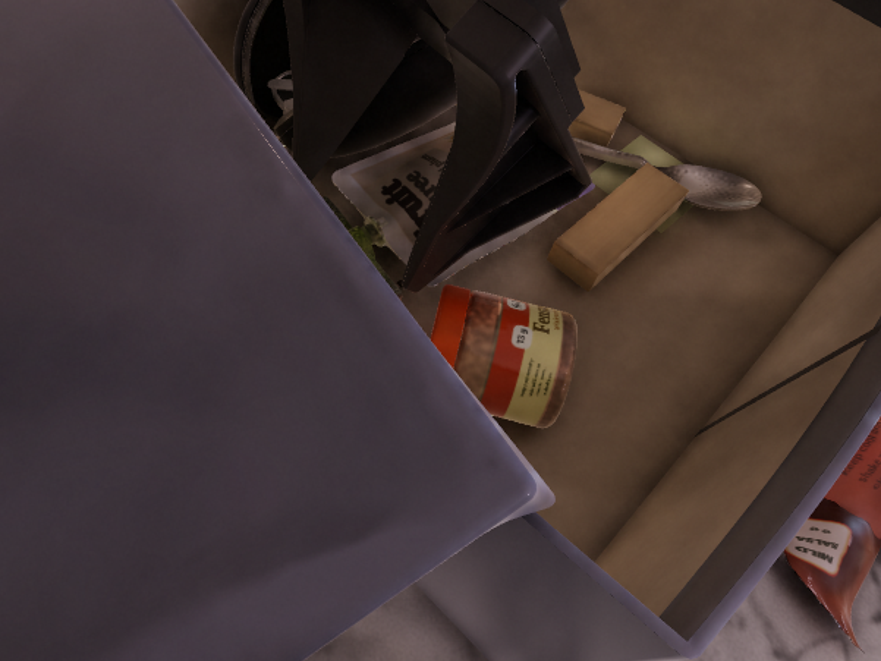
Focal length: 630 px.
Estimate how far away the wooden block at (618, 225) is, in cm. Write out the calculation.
Physical size ≈ 2.7 cm
Edge pixels: (598, 203), (637, 246)
Size in the image = √((637 - 598)² + (246 - 203)²) = 58 px
Depth = focal length × physical size / size in the image = 630 × 2.7 / 58 = 29.3 cm
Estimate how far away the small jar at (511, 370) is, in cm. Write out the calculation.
Physical size ≈ 4.4 cm
Edge pixels: (500, 417), (528, 303)
Size in the image = √((528 - 500)² + (417 - 303)²) = 117 px
Depth = focal length × physical size / size in the image = 630 × 4.4 / 117 = 23.7 cm
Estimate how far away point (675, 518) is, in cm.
19.0
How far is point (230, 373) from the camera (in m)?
0.12
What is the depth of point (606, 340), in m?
0.28
